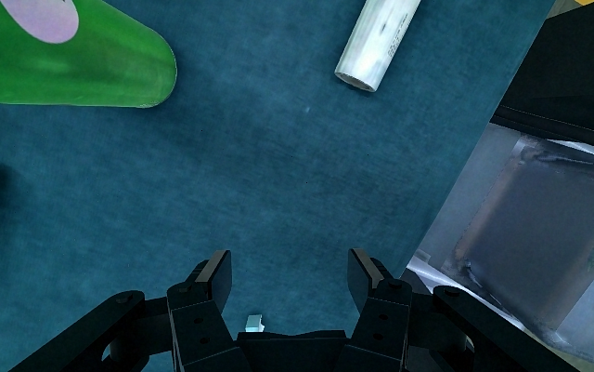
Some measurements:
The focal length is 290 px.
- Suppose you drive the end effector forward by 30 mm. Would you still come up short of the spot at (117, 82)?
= yes
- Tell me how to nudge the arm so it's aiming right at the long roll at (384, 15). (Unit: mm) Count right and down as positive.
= 70, -156
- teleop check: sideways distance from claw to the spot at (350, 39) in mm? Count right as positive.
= 48
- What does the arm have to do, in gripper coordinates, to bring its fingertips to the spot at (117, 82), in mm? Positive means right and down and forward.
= -103, -100, 43
